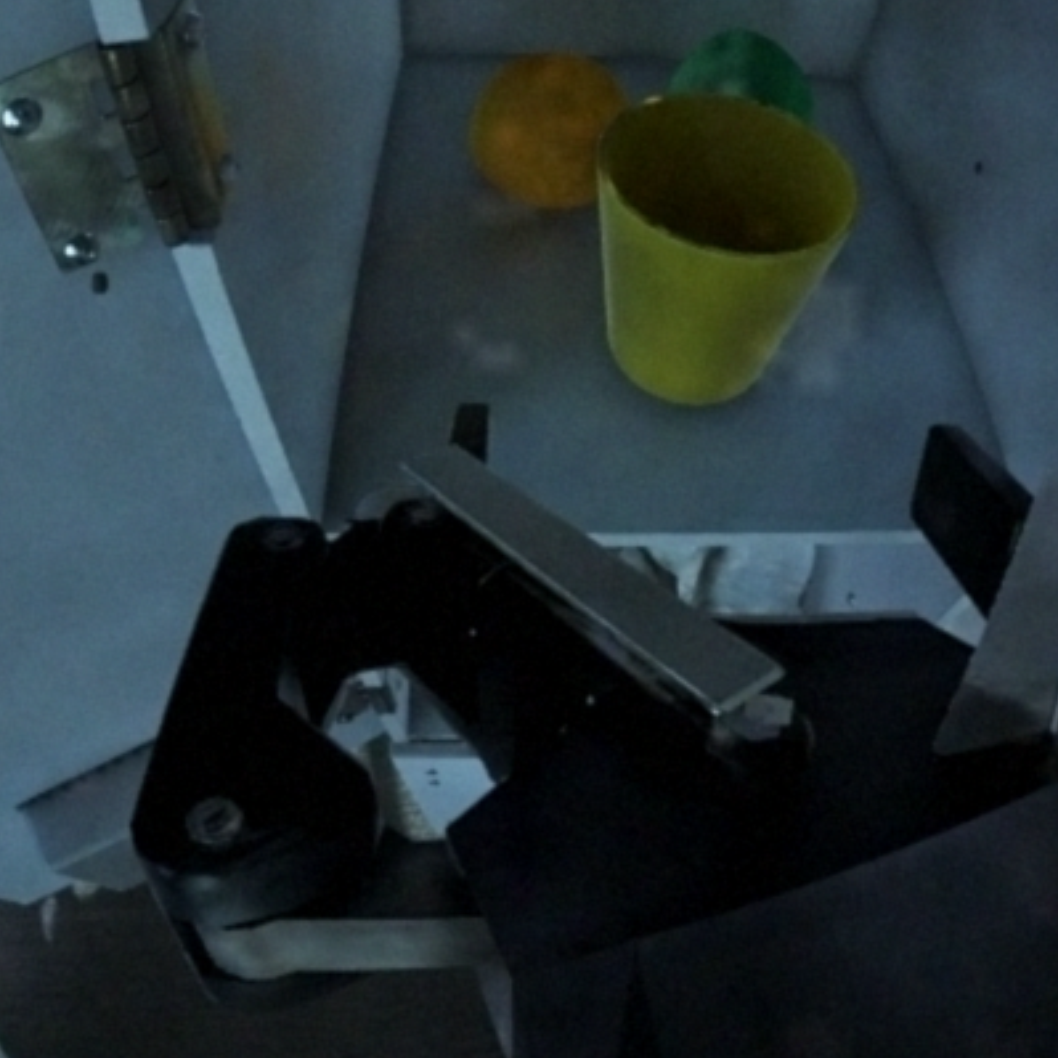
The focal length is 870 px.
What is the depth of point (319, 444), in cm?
26.0
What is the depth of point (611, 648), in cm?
8.5
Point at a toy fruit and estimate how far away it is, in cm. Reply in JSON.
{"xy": [544, 149], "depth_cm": 29.8}
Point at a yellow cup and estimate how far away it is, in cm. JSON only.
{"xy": [677, 250], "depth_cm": 22.0}
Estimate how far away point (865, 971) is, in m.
0.042
